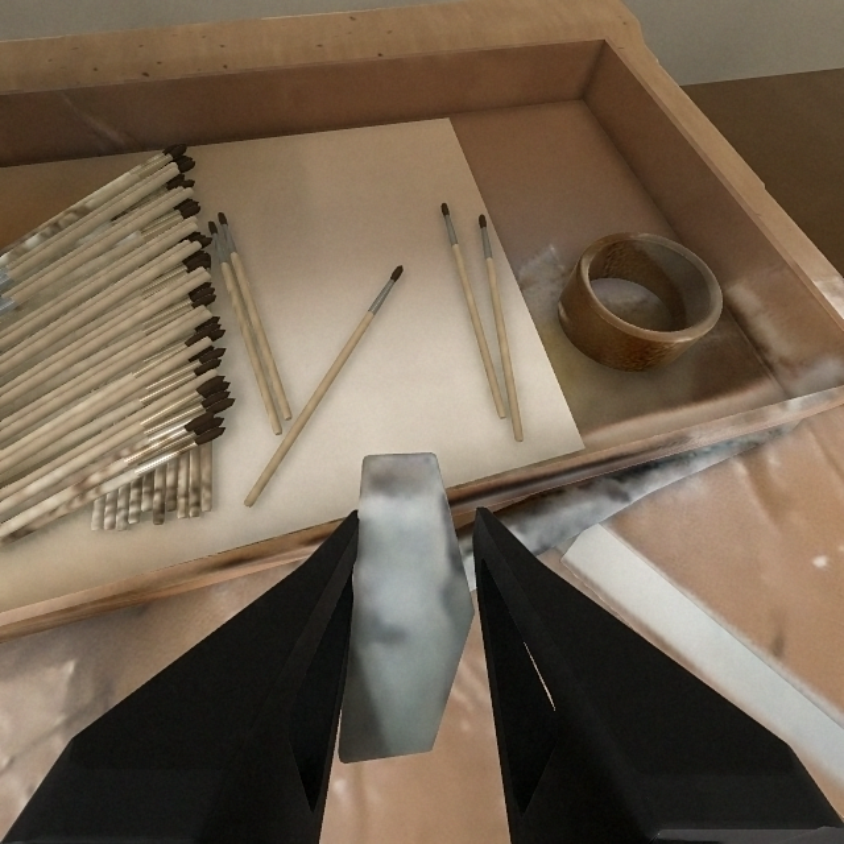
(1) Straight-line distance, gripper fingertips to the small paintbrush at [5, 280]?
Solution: about 0.358m
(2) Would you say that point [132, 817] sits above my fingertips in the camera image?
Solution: no
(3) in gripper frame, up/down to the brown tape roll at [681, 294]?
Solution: 0.038m up
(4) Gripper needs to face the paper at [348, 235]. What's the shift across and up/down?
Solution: 0.058m to the left; 0.075m up
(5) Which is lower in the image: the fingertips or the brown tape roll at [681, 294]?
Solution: the fingertips
